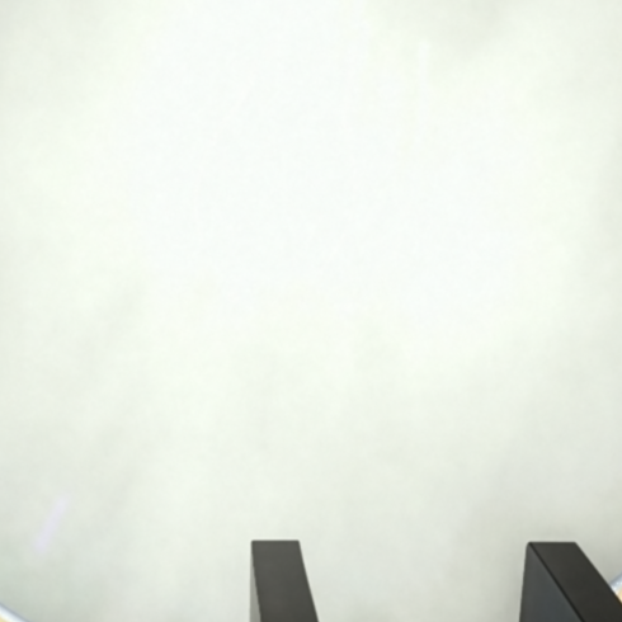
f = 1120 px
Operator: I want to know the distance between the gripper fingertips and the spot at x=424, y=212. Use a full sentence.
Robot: Measured from the fingertips, the spot at x=424, y=212 is 106 millimetres away.
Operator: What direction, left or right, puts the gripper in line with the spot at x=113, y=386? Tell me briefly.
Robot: Measured against the claw, the spot at x=113, y=386 lies left.
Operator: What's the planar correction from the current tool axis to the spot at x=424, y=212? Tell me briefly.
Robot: You'd move 17 millimetres right and 48 millimetres up.
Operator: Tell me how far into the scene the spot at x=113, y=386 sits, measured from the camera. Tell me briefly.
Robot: The spot at x=113, y=386 sits 241 millimetres from the camera.
